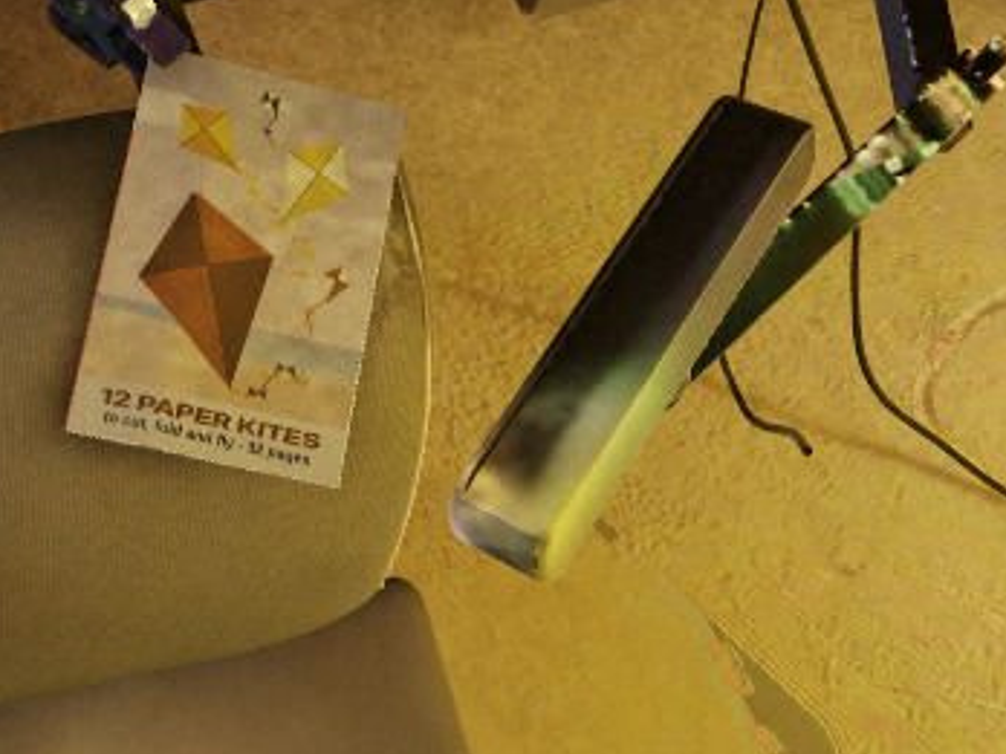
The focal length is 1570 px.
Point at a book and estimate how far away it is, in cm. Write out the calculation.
Position in the image: (215, 249)
Edges: (200, 459), (285, 78)
Apparent span = √((285 − 200)² + (459 − 78)²) = 390 px
True span ≈ 22.8 cm
Distance from the camera = focal length × true span ÷ apparent span = 1570 × 22.8 ÷ 390 = 91.8 cm
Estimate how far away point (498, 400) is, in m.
1.639
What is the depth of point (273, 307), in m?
0.881
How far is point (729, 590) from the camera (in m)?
1.600
